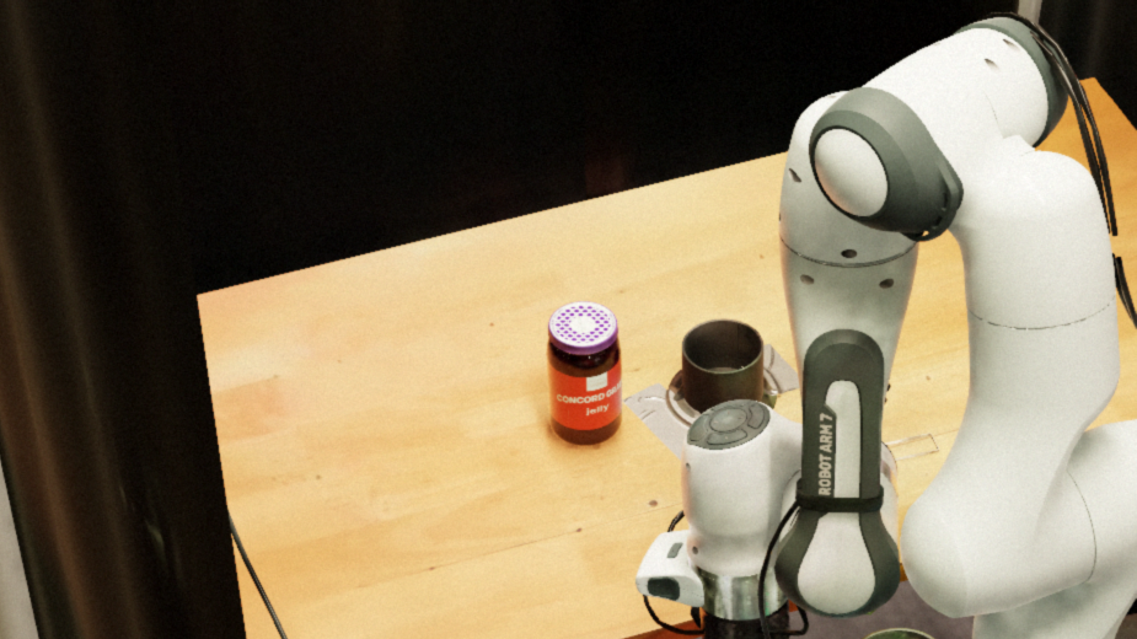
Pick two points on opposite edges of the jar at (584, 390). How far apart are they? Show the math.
Real size: about 7.1 cm
Endpoints: (548, 391), (621, 390)
Apparent size = sqrt((621 - 548)^2 + (391 - 390)^2) = 73 px
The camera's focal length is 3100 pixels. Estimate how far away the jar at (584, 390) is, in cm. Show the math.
Depth = focal length * real size / apparent size = 3100 * 7.1 / 73 = 301.5 cm
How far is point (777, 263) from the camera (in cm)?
318.4
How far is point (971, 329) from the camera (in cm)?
230.2
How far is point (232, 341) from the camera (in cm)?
313.1
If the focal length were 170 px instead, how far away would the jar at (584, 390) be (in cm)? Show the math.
Depth = focal length * real size / apparent size = 170 * 7.1 / 73 = 16.5 cm
